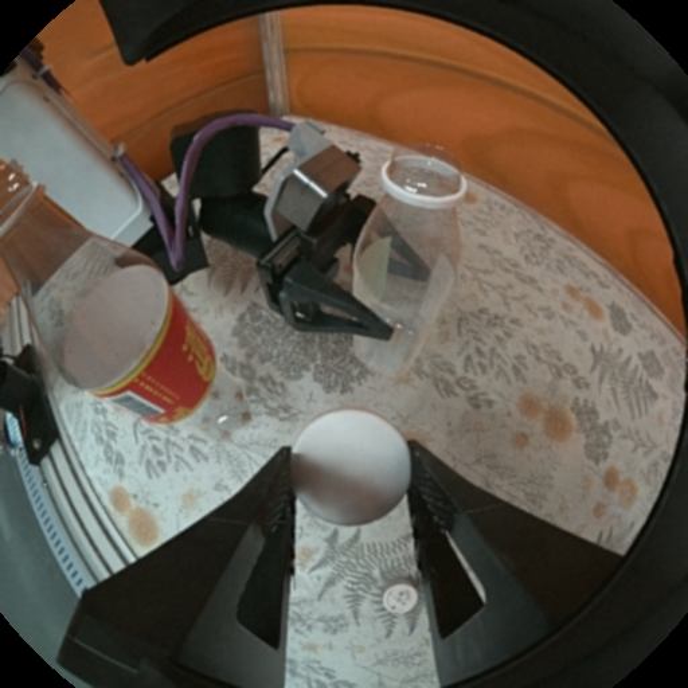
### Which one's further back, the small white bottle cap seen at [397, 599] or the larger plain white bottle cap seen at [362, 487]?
The small white bottle cap

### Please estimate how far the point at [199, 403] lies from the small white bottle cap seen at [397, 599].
8.3 in

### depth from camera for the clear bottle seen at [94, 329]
3.3 in

